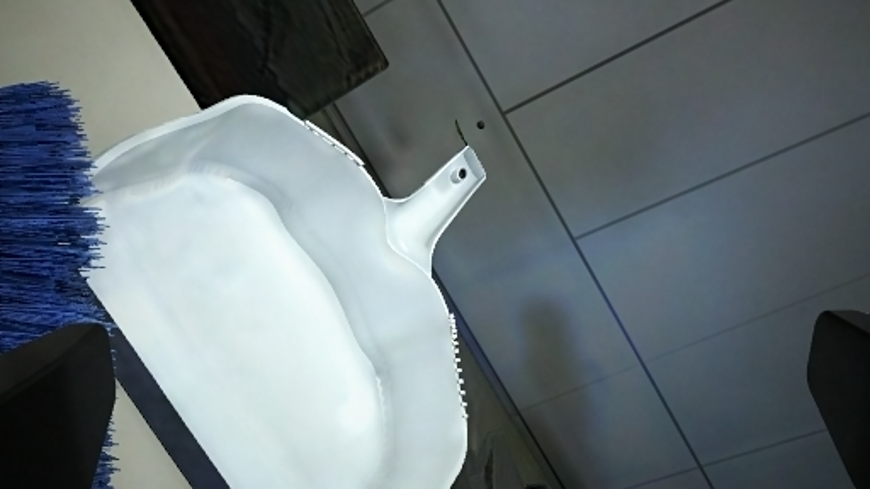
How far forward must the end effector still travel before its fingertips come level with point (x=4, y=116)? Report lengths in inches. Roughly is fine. 9 inches.
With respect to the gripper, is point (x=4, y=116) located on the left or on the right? Left.
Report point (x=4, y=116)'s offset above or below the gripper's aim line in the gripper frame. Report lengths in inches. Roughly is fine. 1 inch down.
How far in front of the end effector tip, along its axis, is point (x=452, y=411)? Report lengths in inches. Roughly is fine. 15 inches.
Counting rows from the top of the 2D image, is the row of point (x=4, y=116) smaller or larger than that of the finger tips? The row number is smaller for point (x=4, y=116).
